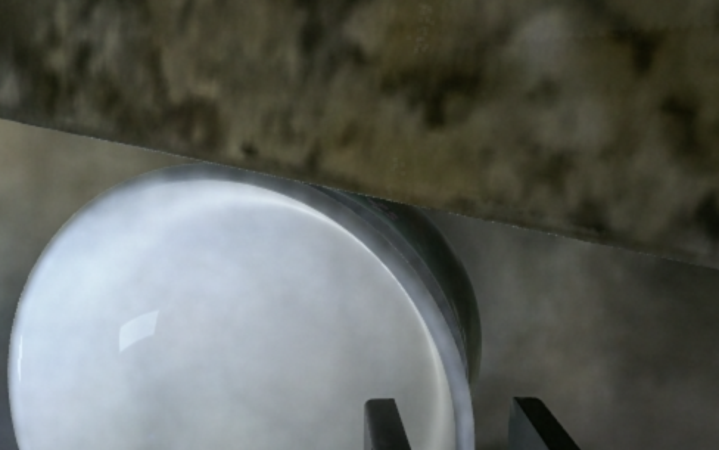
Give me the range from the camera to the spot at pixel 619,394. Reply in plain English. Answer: The z-distance from the camera to the spot at pixel 619,394 is 254 mm.
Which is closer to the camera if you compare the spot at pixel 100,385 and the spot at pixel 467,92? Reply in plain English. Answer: Looking at the spot at pixel 100,385 and the spot at pixel 467,92, the camera sits closer to the spot at pixel 467,92.
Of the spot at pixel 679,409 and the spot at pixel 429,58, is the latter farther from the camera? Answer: No
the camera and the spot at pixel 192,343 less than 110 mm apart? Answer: No
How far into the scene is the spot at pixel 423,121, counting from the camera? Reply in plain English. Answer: The camera sees the spot at pixel 423,121 at a depth of 91 mm.
